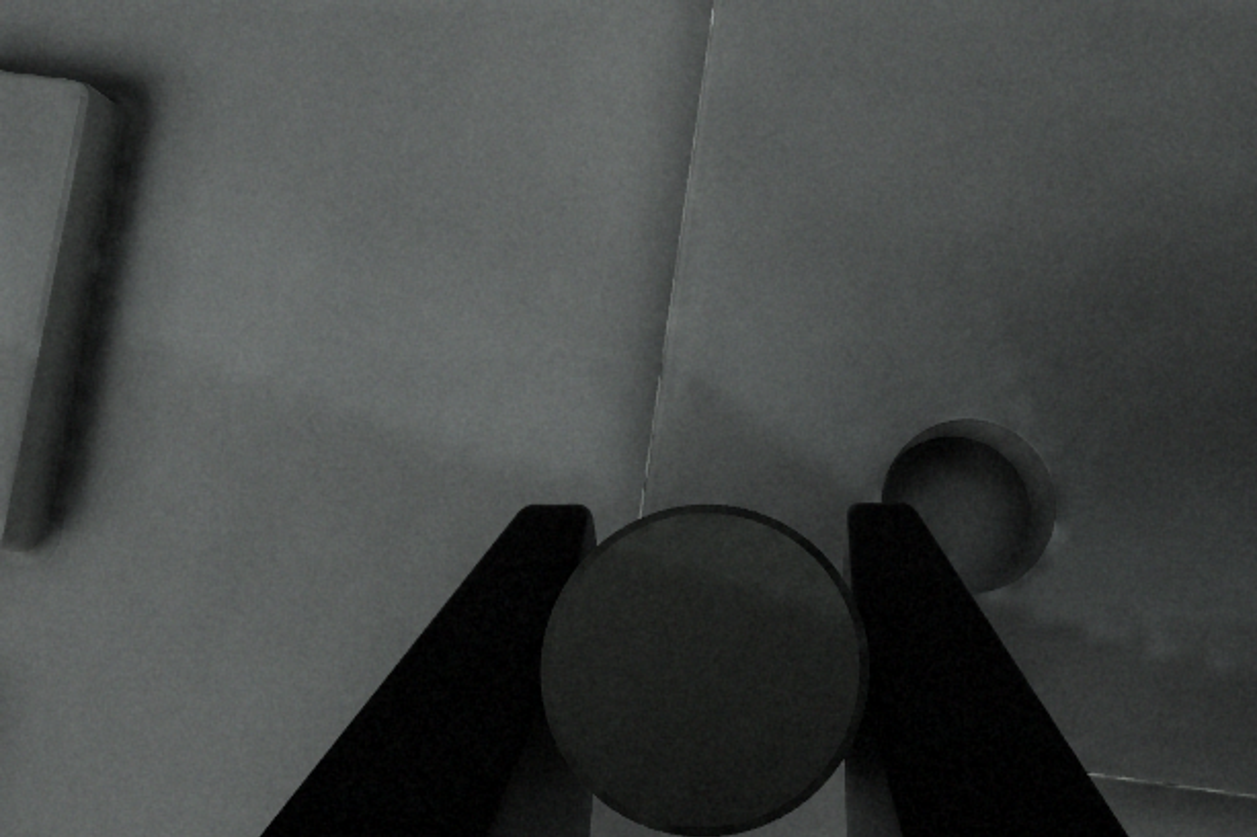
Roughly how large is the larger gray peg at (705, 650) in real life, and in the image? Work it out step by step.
Actual size ≈ 1.6 cm
Edges: (705, 504), (705, 836)
Size in pixels = 836 − 504 = 332 px
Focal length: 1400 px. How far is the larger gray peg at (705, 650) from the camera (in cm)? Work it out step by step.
Distance = focal length × actual size / size in pixels = 1400 × 1.6 / 332 = 6.7 cm
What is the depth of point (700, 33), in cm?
15.5
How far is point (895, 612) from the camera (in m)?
0.075
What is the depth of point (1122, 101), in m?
0.140
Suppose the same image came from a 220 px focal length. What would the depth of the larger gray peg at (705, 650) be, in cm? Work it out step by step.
Distance = focal length × actual size / size in pixels = 220 × 1.6 / 332 = 1.1 cm
